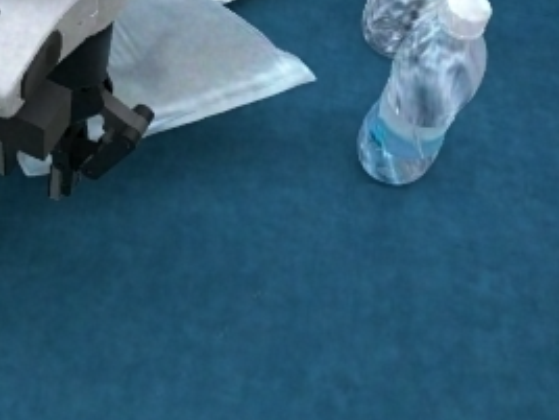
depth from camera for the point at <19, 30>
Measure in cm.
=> 40.7 cm
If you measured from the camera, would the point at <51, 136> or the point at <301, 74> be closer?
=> The point at <51, 136>
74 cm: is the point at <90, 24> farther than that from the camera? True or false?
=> False
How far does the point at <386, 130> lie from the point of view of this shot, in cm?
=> 72.3 cm
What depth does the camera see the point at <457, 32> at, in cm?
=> 64.3 cm
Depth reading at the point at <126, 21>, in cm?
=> 65.1 cm
